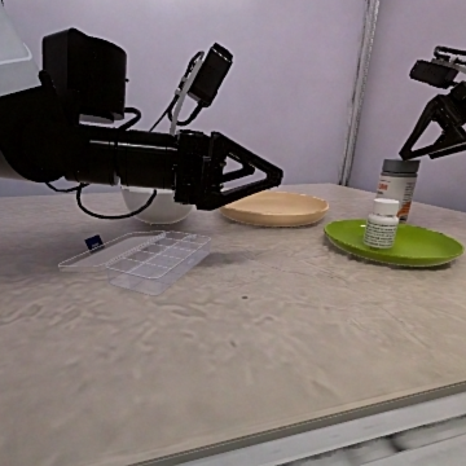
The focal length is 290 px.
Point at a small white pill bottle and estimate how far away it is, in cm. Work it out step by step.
Location: (379, 232)
Opposite edges: (377, 246), (383, 215)
Span in pixels = √((383 - 377)² + (246 - 215)²) = 32 px
Physical span ≈ 4.1 cm
Distance = focal length · physical span / span in pixels = 290 · 4.1 / 32 = 37.2 cm
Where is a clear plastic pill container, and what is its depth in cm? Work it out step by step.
Location: (128, 260)
Opposite edges: (59, 263), (198, 263)
Span in pixels = 198 - 59 = 139 px
Physical span ≈ 15.5 cm
Distance = focal length · physical span / span in pixels = 290 · 15.5 / 139 = 32.3 cm
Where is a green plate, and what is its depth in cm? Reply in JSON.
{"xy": [414, 241], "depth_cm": 39.6}
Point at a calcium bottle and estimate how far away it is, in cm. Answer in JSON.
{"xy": [400, 167], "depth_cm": 44.5}
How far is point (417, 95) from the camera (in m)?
0.723
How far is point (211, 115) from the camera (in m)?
0.832
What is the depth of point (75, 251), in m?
0.372
